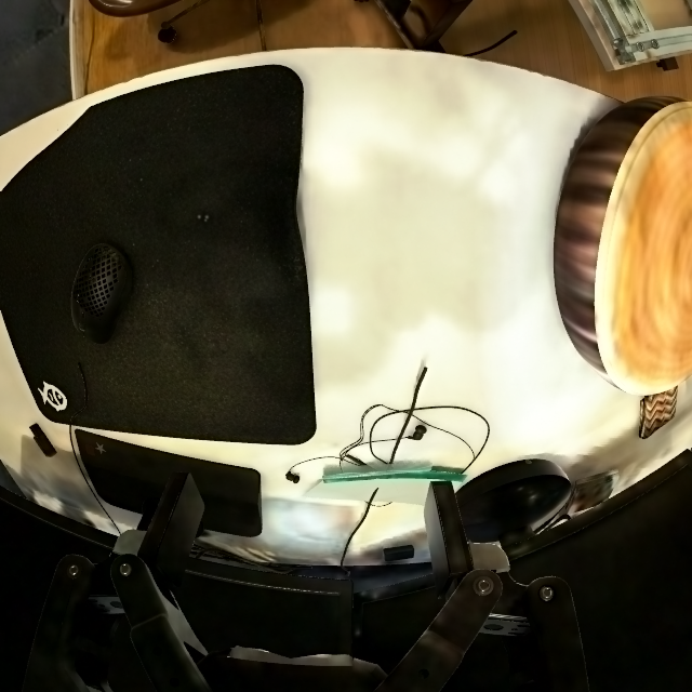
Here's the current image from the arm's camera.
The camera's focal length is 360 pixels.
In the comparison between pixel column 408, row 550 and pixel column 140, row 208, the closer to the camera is pixel column 140, row 208.
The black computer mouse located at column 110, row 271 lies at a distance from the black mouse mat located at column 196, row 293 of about 3.6 in.
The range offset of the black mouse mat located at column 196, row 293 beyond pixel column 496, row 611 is 10.1 in.
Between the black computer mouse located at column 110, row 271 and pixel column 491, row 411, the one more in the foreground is the black computer mouse located at column 110, row 271.
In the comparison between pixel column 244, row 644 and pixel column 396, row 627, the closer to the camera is pixel column 244, row 644.
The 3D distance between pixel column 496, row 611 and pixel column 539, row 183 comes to 13.2 in.
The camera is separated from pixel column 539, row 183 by 10.9 in.
